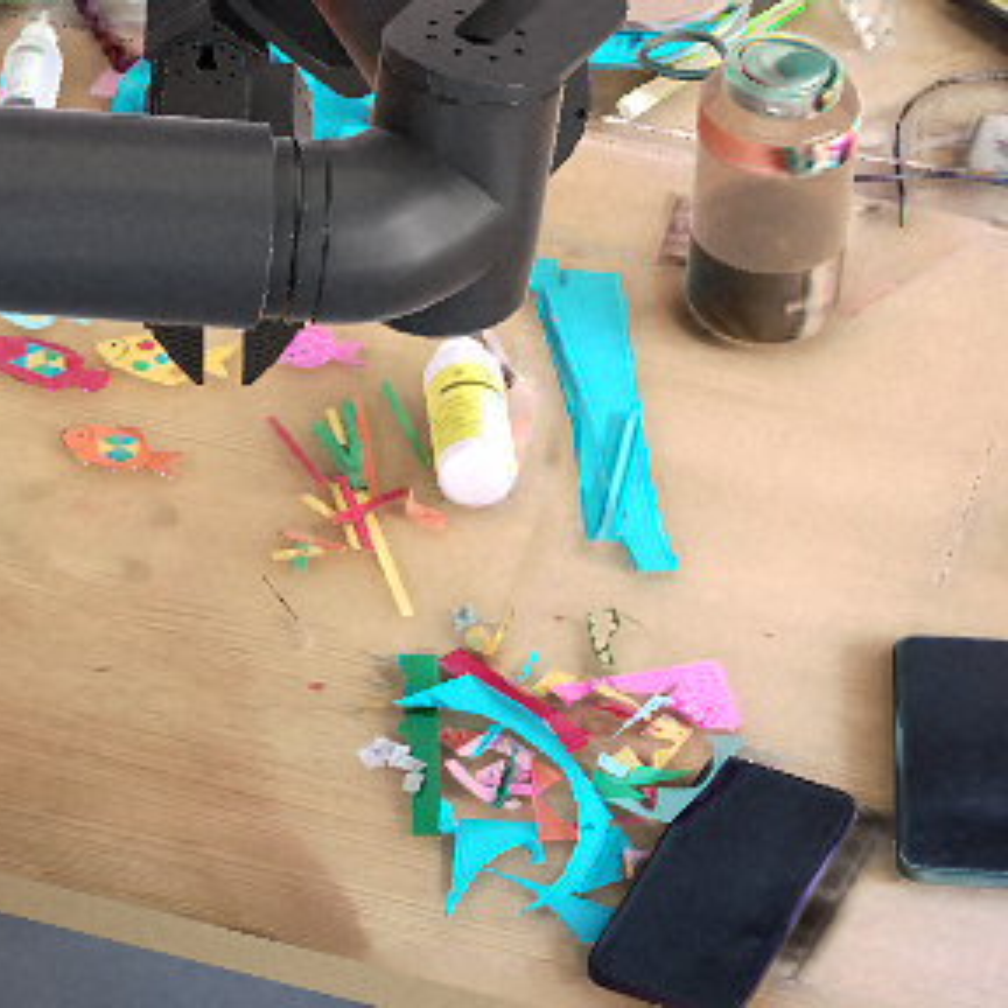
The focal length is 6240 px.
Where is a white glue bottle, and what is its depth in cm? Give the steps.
Pixel: (449, 386)
Edge pixels: (431, 431), (507, 420)
Apparent size = √((507 - 431)² + (431 - 420)²) = 77 px
True size ≈ 3.8 cm
Depth = focal length × true size / apparent size = 6240 × 3.8 / 77 = 307.9 cm
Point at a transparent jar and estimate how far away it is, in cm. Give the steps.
Pixel: (754, 285)
Edge pixels: (749, 35), (749, 342)
Apparent size = 342 - 35 = 307 px
True size ≈ 16.0 cm
Depth = focal length × true size / apparent size = 6240 × 16.0 / 307 = 325.2 cm
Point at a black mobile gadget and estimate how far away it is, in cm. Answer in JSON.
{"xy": [719, 946], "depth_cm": 282.3}
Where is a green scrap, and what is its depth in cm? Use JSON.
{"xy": [425, 810], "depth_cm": 290.3}
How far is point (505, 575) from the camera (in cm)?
303.8
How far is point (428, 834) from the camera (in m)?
2.890
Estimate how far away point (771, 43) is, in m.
3.125
